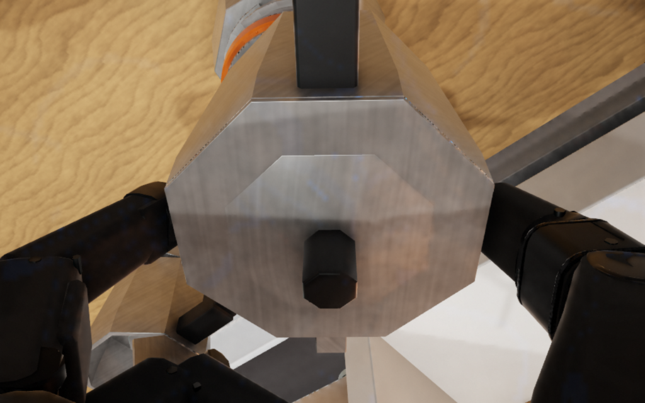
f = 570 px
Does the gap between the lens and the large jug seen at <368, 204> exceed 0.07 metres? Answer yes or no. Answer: Yes
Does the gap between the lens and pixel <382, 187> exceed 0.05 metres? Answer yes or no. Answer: Yes
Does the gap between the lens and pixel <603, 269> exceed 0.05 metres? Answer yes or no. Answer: Yes
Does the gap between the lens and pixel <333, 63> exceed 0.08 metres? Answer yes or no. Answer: Yes
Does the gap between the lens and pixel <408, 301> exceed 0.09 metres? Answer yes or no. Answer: Yes
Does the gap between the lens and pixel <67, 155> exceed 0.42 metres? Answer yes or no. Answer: No
